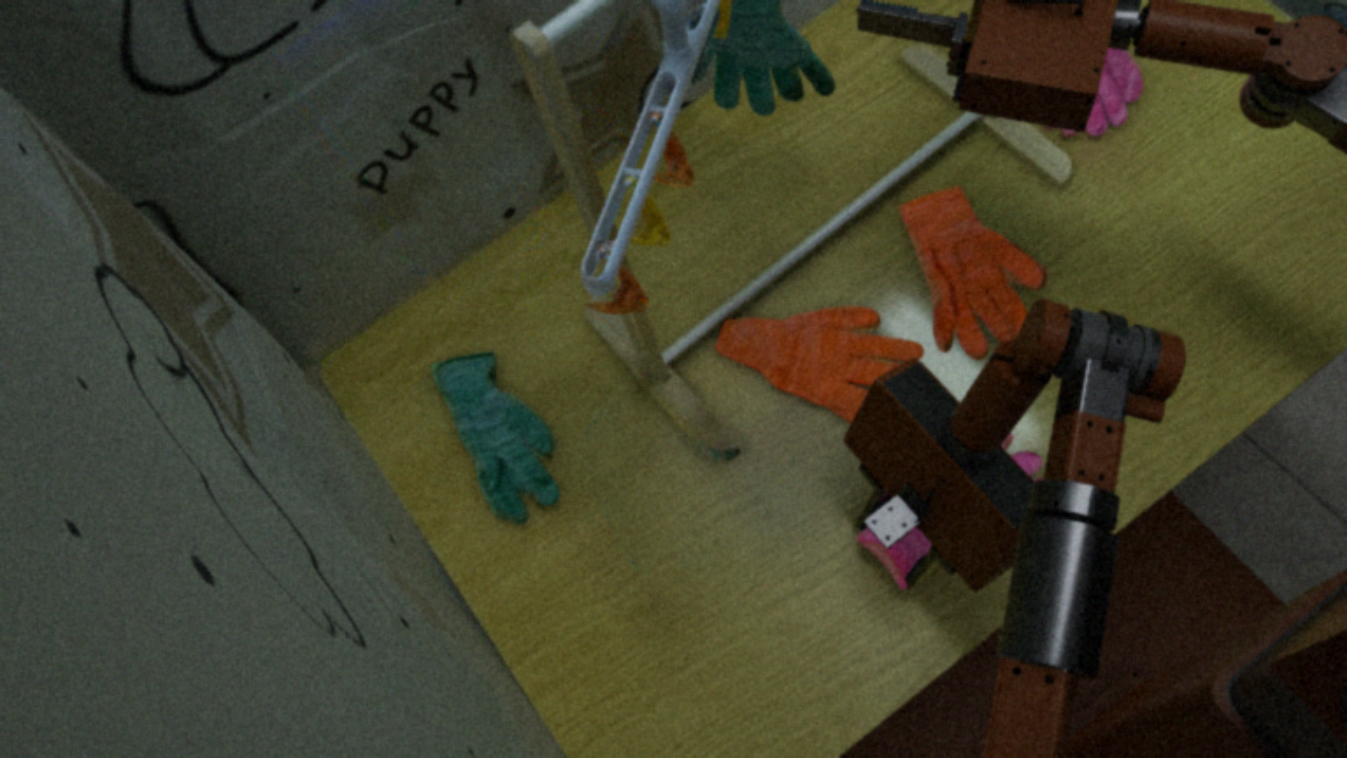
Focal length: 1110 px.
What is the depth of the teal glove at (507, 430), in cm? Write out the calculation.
True span ~ 7.5 cm
Edges: (466, 448), (540, 417)
Apparent span = sqrt((540 - 466)**2 + (448 - 417)**2) = 80 px
Distance from the camera = focal length * true span / apparent span = 1110 * 7.5 / 80 = 104.1 cm
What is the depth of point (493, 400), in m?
1.06
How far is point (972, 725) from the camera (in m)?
1.34
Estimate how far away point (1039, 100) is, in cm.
75.4
